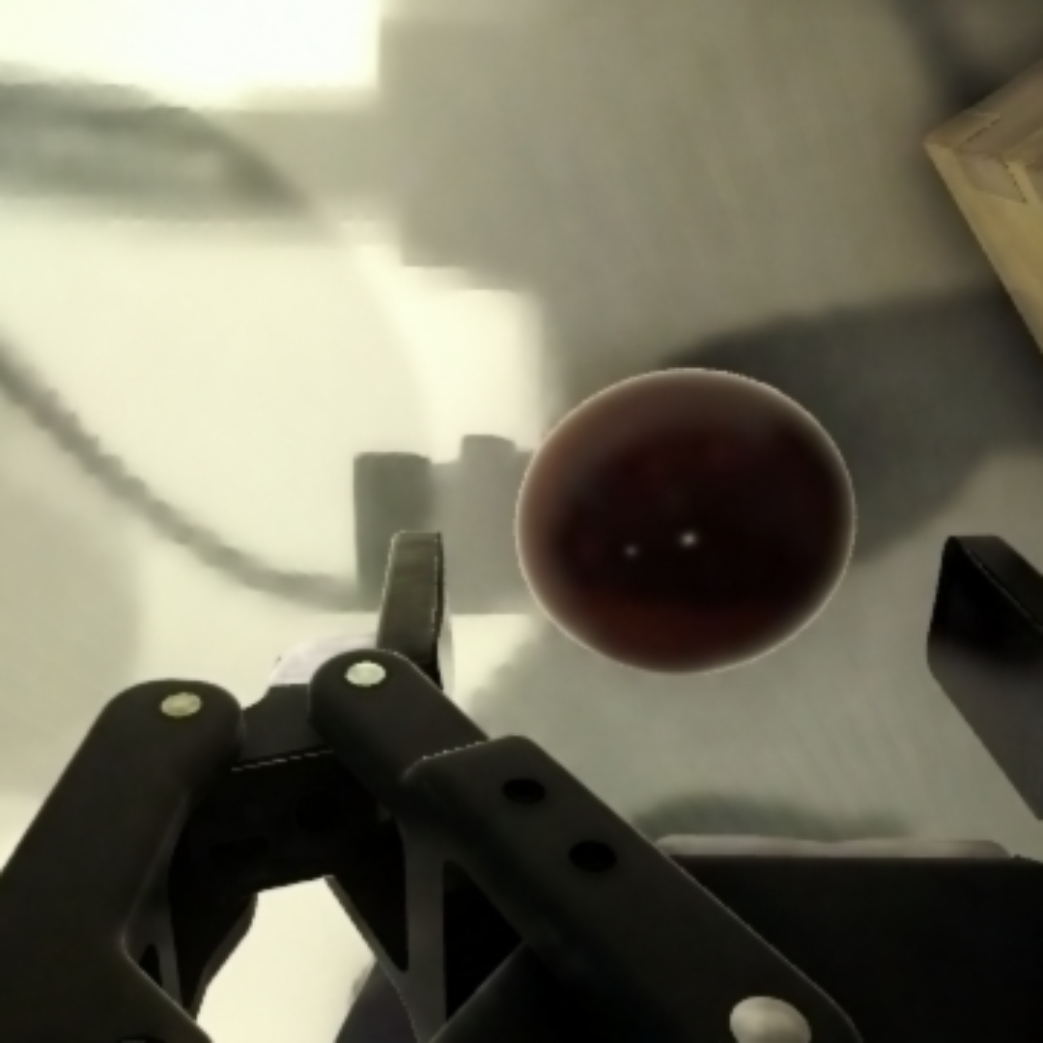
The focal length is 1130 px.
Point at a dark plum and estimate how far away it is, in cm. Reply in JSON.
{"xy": [746, 554], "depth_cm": 17.1}
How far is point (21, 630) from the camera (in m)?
0.245
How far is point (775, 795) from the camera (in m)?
0.249
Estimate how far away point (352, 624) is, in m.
0.240
